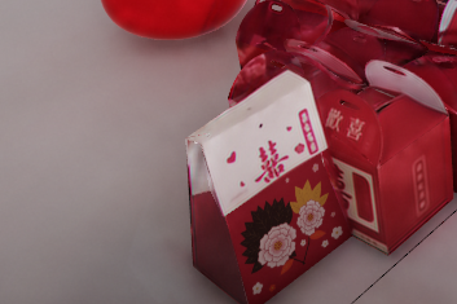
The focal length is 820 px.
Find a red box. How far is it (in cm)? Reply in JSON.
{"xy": [383, 137], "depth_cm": 67.7}
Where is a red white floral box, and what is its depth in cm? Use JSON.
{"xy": [249, 183], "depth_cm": 62.9}
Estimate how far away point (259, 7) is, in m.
0.876
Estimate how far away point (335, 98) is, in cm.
68.9
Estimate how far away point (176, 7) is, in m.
1.027
